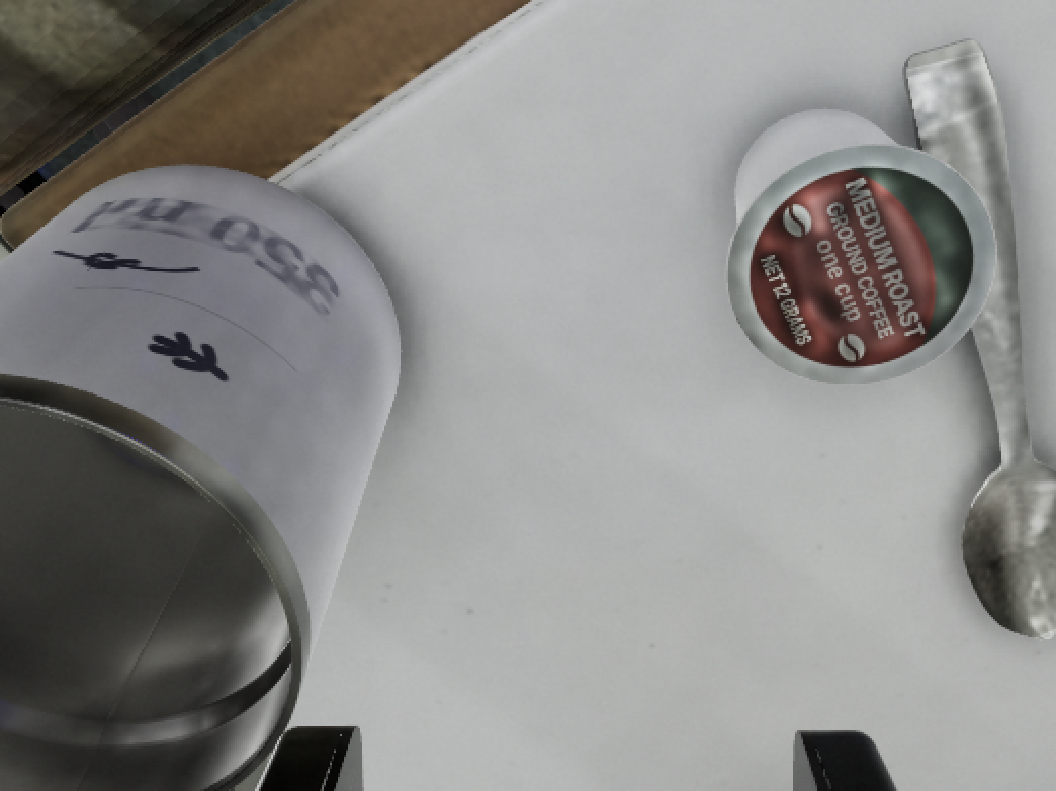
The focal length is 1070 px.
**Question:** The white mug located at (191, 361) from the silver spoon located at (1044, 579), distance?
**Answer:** 22.3 cm

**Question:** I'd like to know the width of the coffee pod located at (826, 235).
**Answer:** 5.2 cm

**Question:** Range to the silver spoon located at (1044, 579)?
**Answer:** 27.8 cm

